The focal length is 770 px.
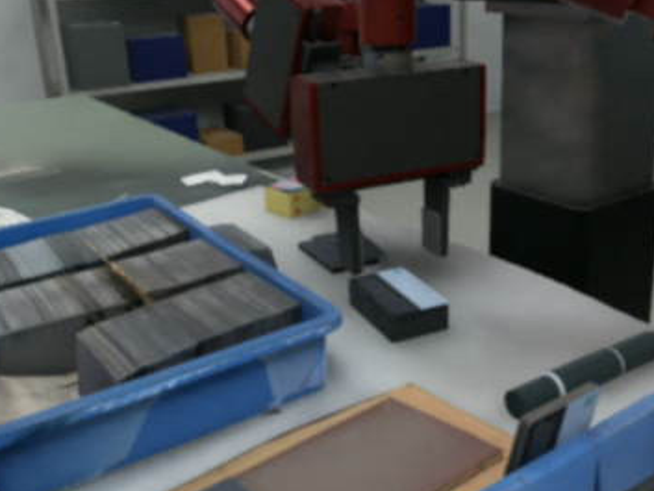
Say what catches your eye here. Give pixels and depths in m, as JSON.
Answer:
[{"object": "flat brown board", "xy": [352, 486], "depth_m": 0.451}]

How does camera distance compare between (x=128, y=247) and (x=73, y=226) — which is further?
(x=73, y=226)

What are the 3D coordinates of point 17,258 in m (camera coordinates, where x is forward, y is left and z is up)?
(0.702, 0.275, -0.011)

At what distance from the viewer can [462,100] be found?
1.971ft

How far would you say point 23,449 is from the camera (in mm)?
453

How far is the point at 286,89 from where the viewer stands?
0.761 m

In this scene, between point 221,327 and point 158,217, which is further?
point 158,217

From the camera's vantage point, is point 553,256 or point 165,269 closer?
point 165,269

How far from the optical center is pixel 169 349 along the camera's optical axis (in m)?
0.521

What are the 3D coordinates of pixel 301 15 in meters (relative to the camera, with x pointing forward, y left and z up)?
(0.707, 0.024, 0.211)

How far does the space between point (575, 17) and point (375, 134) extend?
14.89 inches

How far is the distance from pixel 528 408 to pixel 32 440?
306 mm

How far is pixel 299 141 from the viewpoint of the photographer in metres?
0.590

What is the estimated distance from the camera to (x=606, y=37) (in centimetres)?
84.3

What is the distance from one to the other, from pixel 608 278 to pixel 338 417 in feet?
1.826

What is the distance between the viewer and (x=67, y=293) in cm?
62.1

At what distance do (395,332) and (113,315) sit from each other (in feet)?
0.717

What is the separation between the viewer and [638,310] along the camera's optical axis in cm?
100.9
